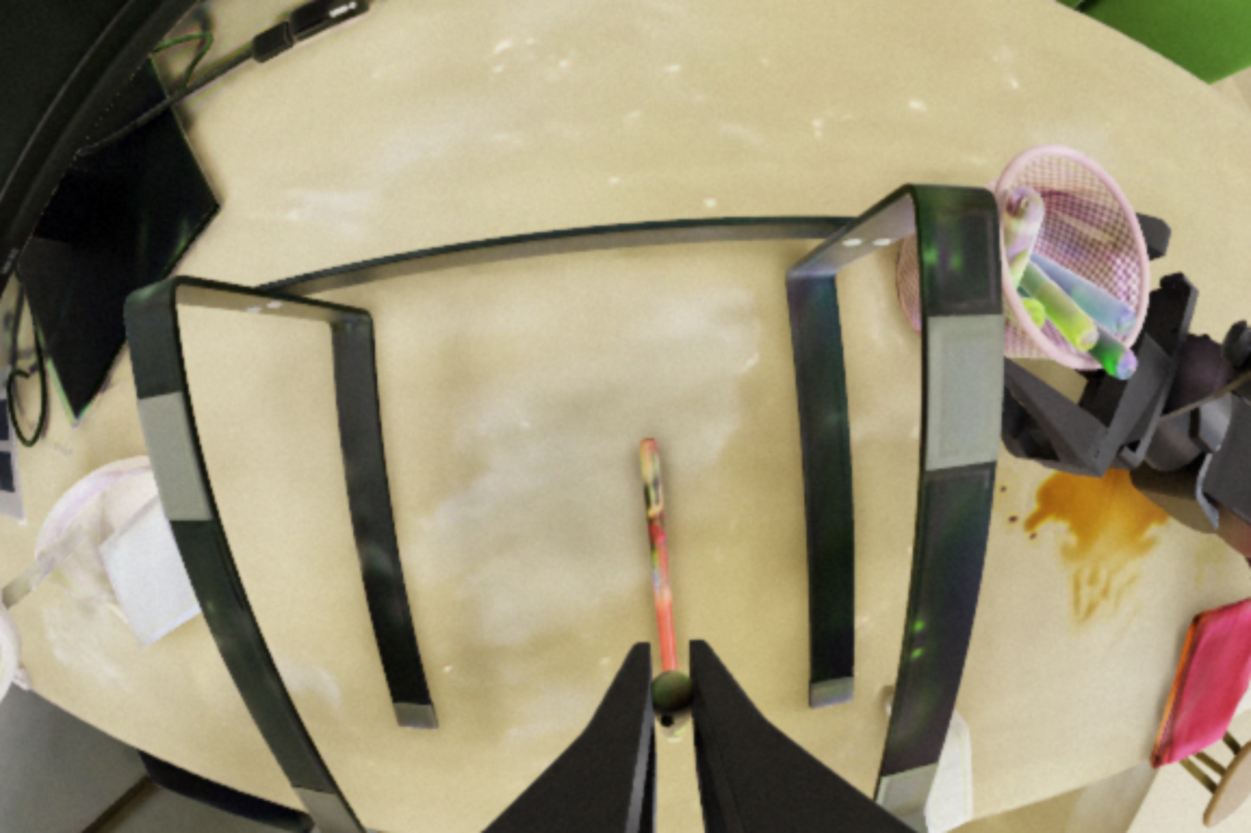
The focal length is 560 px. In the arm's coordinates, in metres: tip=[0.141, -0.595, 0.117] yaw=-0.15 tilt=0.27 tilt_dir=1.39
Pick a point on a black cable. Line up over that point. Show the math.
Black cable: at (328, 7)
Going straight down, the gripper lands at: (655, 495)
Gap right in the image ~ -0.179 m
Gap up in the image ~ 0.292 m
Image right, in the arm's axes = (cos(yaw), sin(yaw)) = (cos(-0.15), sin(-0.15)) = (0.989, -0.149)
Image up, in the arm's axes = (-sin(yaw), cos(yaw)) = (0.149, 0.989)
Move = gap right * image right + gap up * image up = -0.179 * (0.989, -0.149) + 0.292 * (0.149, 0.989) = (-0.134, 0.315) m
Target = tip + move = (0.141, -0.595) + (-0.134, 0.315) = (0.007, -0.280) m
Distance to move = sqrt((-0.134)**2 + 0.315**2) = 0.342 m
Lined up already (within 0.02 m)? 0.342 >= 0.02, so no
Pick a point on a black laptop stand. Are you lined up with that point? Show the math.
Black laptop stand: at (948, 369)
Going straight down, the gripper lands at: (655, 495)
Gap right in the image ~ 0.075 m
Gap up in the image ~ 0.055 m
Image right, in the arm's axes = (cos(yaw), sin(yaw)) = (cos(-0.15), sin(-0.15)) = (0.989, -0.149)
Image up, in the arm's axes = (-sin(yaw), cos(yaw)) = (0.149, 0.989)
Move = gap right * image right + gap up * image up = 0.075 * (0.989, -0.149) + 0.055 * (0.149, 0.989) = (0.082, 0.043) m
Target = tip + move = (0.141, -0.595) + (0.082, 0.043) = (0.223, -0.552) m
Distance to move = sqrt(0.082**2 + 0.043**2) = 0.093 m
Lined up (within 0.02 m)? 0.093 >= 0.02, so no
